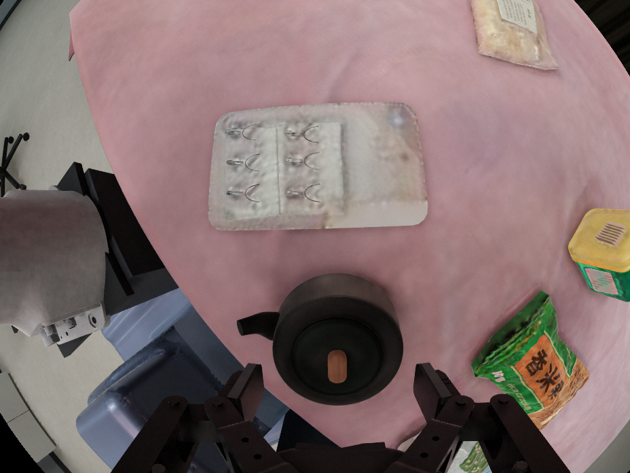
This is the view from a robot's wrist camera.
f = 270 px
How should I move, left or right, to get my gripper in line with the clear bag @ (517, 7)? right
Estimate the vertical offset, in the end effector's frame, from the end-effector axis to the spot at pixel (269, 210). up 9.7 cm
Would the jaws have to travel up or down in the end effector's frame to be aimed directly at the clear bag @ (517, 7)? up
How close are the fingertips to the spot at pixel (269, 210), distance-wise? roughly 13.1 cm
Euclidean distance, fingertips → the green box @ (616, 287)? roughly 28.3 cm
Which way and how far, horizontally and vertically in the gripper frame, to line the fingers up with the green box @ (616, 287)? right 28.2 cm and up 1.7 cm
